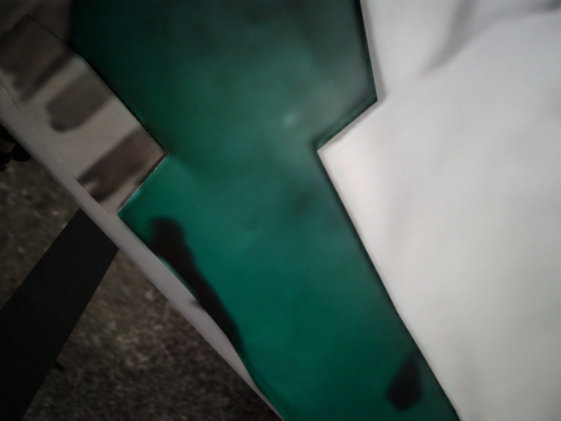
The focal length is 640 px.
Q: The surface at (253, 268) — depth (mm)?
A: I'd say 200 mm.
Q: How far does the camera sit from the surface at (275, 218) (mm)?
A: I'd say 192 mm.
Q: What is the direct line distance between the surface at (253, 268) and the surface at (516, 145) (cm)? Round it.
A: 8 cm or so.
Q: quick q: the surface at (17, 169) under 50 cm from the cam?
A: no
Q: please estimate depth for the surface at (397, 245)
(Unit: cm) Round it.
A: Roughly 19 cm.
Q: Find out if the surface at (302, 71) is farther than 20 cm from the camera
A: no
